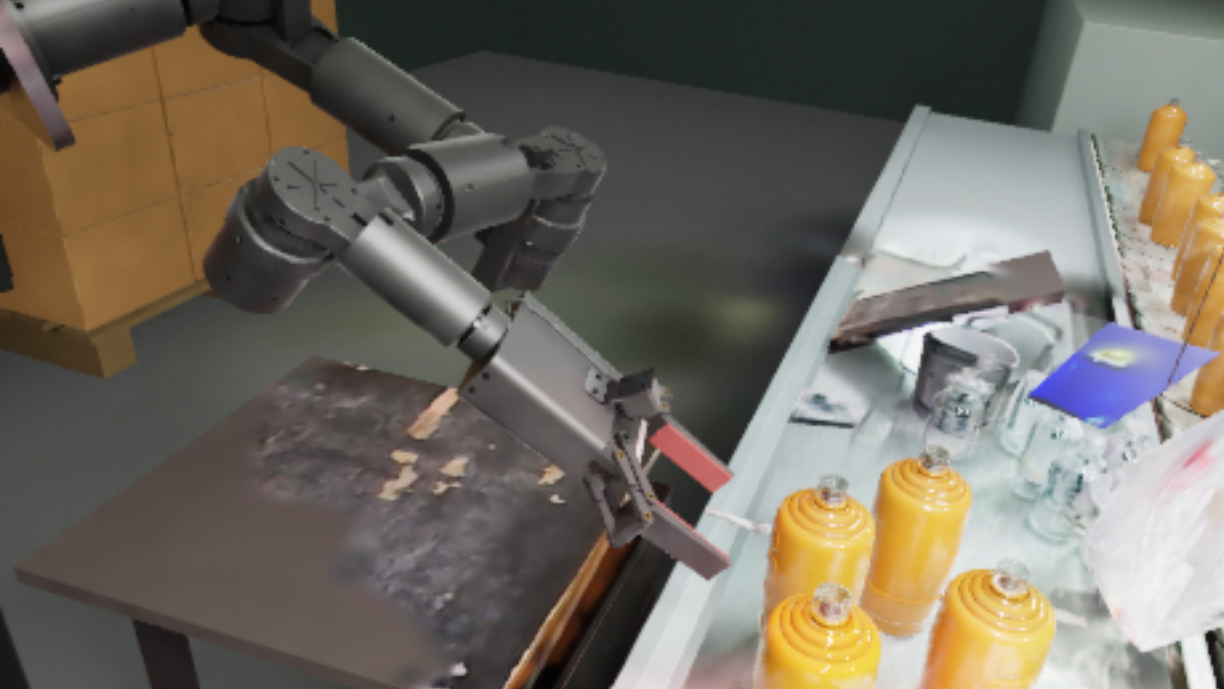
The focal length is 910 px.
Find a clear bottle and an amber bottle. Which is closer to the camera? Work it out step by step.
Clear bottle: at (1065, 498), depth ≈ 101.1 cm
Amber bottle: at (804, 639), depth ≈ 63.2 cm
Compare the depths: 63.2 < 101.1
Closer: amber bottle
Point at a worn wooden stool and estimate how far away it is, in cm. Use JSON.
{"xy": [419, 557], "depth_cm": 116.9}
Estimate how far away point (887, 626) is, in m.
0.869
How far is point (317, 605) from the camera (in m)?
1.081
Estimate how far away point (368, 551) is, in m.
1.168
